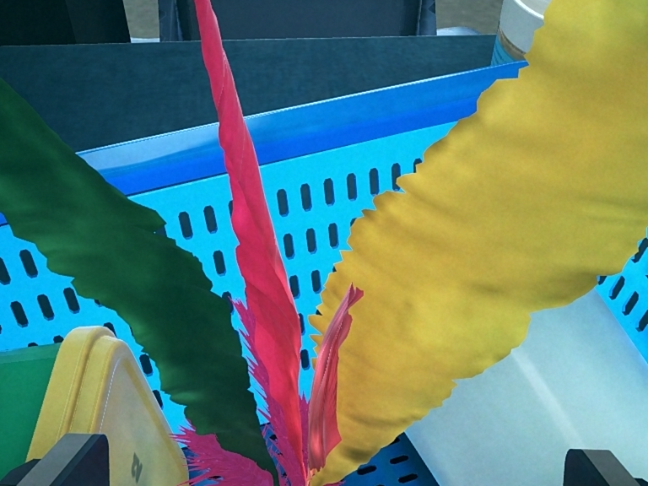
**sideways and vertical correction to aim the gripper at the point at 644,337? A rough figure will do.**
4 in right; 0 in up

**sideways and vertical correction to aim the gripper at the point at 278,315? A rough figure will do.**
1 in left; 1 in up

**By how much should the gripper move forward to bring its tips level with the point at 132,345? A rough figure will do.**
4 in

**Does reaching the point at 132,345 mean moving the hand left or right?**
left

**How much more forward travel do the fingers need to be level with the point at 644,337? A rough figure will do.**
4 in

